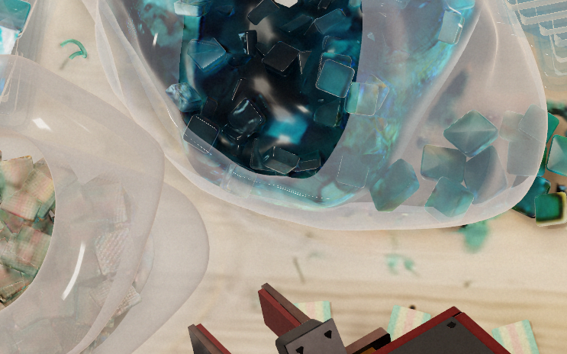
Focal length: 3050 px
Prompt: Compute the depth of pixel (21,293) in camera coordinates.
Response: roughly 1.61m

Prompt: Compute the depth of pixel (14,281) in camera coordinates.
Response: roughly 1.61m

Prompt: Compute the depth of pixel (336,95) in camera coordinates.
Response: roughly 1.58m

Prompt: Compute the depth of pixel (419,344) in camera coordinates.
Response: roughly 1.46m

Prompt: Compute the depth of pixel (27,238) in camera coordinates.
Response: roughly 1.62m

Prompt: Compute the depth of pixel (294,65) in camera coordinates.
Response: roughly 1.61m

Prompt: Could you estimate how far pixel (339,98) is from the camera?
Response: roughly 1.59m

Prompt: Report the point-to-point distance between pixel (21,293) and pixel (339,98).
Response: roughly 0.20m

